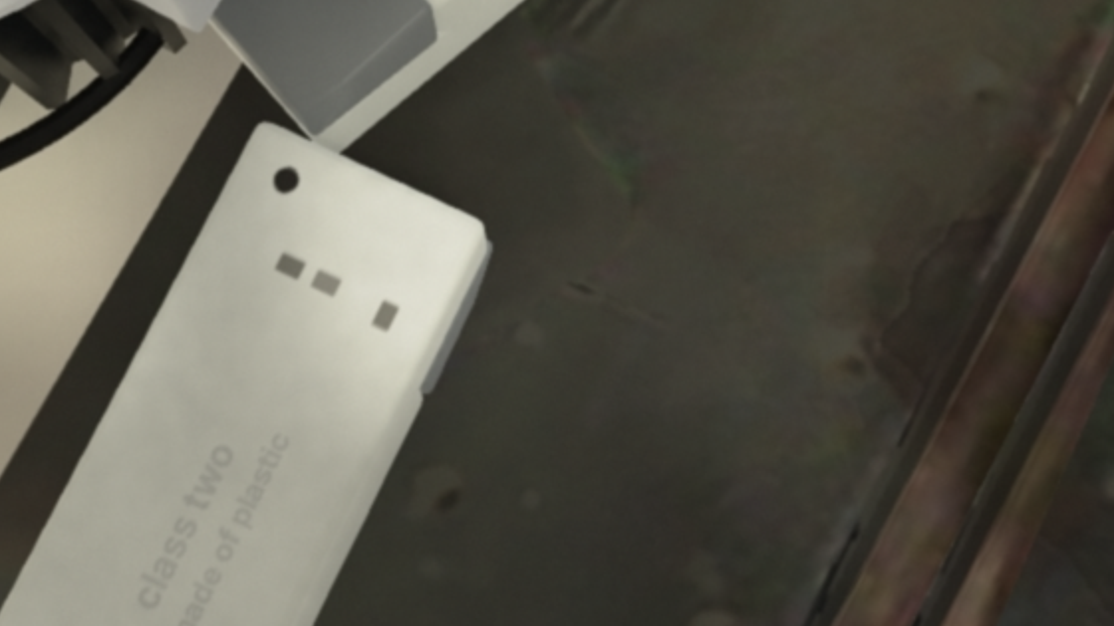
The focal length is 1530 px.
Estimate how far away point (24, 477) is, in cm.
19.5
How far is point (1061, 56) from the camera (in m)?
0.205
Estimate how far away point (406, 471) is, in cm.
19.5
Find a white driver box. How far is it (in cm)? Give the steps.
Location: (318, 287)
Edges: (107, 410), (353, 540)
Apparent size = √((353 - 107)² + (540 - 410)²) = 278 px
True size ≈ 3.2 cm
Distance = focal length × true size / apparent size = 1530 × 3.2 / 278 = 17.6 cm
